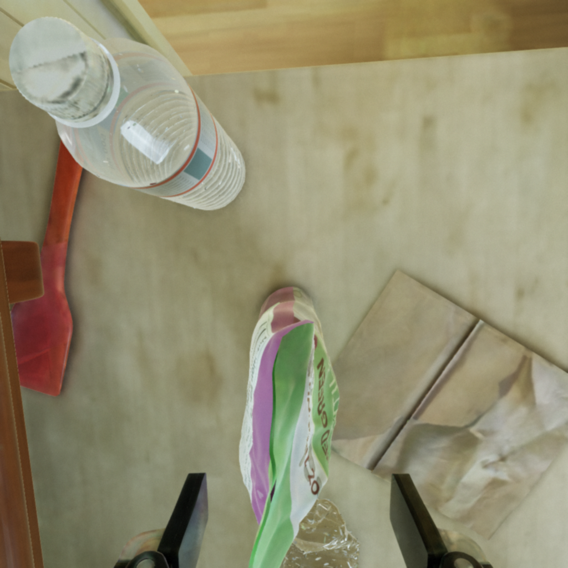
What's the camera depth reading for the clear water bottle at pixel (147,122)? A rough figure will do.
Answer: 15 centimeters
What's the camera depth reading for the point at (556,82)? A rough figure will do.
Answer: 28 centimeters
What's the camera depth reading for the point at (268,558)? A rough figure will do.
Answer: 14 centimeters
